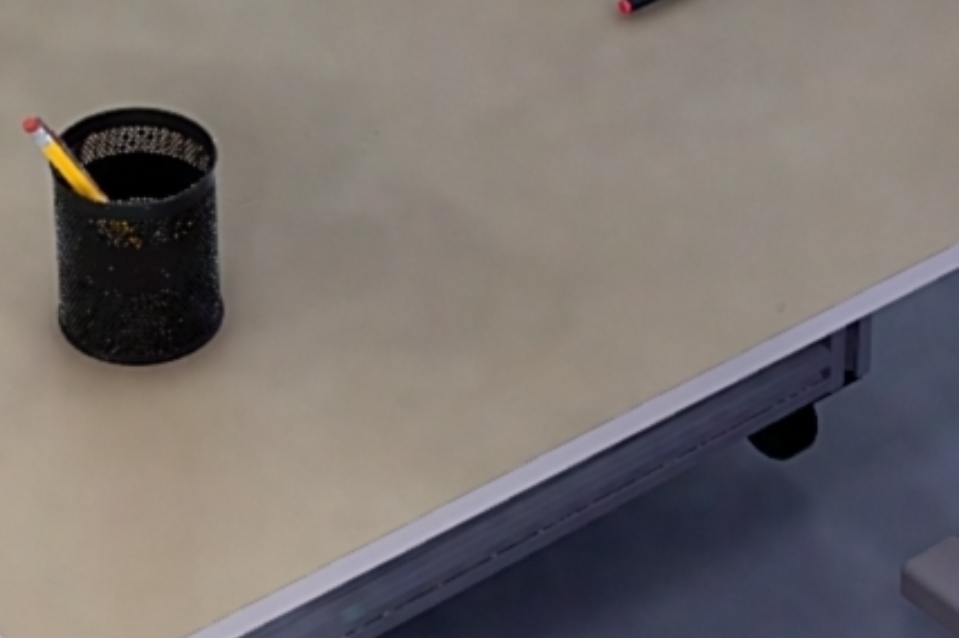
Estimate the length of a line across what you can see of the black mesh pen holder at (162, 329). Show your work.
Real size ~ 12.7 cm
Edges: (131, 108), (142, 365)
Apparent size = sqrt((142 - 131)**2 + (365 - 108)**2) = 257 px
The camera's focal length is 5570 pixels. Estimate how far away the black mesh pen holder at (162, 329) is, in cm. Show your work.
Distance from the camera = focal length * real size / apparent size = 5570 * 12.7 / 257 = 275.2 cm
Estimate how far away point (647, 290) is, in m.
2.784
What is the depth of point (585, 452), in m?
2.701
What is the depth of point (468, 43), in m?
2.967
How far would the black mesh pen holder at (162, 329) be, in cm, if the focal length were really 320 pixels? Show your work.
Distance from the camera = focal length * real size / apparent size = 320 * 12.7 / 257 = 15.8 cm
